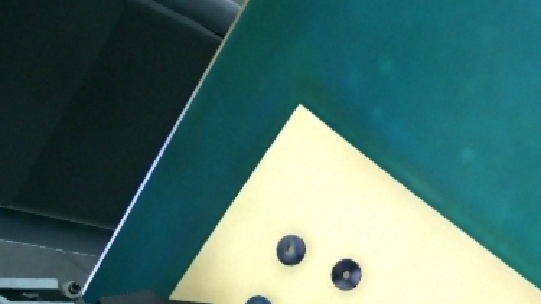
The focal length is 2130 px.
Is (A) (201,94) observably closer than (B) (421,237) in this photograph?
No

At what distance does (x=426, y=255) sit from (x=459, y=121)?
6.5cm

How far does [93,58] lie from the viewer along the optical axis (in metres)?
1.31

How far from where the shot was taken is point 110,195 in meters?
1.45

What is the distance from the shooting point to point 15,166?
4.259ft

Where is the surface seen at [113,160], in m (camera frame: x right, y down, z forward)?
(-0.105, 0.006, 1.422)

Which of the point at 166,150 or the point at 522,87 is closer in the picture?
the point at 522,87

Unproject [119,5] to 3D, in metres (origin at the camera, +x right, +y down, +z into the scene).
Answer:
(-0.093, -0.090, 1.306)

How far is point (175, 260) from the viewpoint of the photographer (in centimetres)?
104.6

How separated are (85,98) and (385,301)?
0.40m

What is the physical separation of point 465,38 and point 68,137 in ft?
1.34

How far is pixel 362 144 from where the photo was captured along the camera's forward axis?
3.328 feet

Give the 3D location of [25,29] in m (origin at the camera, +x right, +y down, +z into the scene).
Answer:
(-0.138, -0.069, 1.202)

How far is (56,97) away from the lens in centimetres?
129.7

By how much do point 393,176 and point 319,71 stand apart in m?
0.07

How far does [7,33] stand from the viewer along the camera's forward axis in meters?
1.18

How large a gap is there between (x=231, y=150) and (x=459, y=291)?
0.14 m

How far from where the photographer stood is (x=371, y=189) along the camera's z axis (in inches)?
39.61

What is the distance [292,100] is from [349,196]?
0.06 meters

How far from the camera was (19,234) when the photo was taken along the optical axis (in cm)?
138.3
